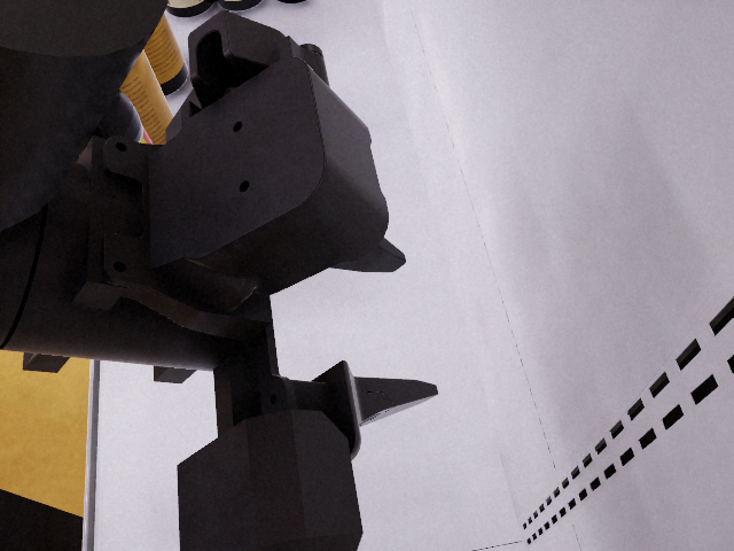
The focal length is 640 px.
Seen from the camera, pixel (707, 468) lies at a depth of 183 millimeters.
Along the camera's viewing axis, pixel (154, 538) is 511 millimeters out.
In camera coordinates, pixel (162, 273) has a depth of 167 millimeters.
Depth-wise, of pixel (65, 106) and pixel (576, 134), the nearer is pixel (65, 106).
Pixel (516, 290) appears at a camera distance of 364 millimeters.
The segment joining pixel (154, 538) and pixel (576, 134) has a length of 455 millimeters.
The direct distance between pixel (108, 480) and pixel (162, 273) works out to 440 millimeters.
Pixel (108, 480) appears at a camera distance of 536 millimeters.
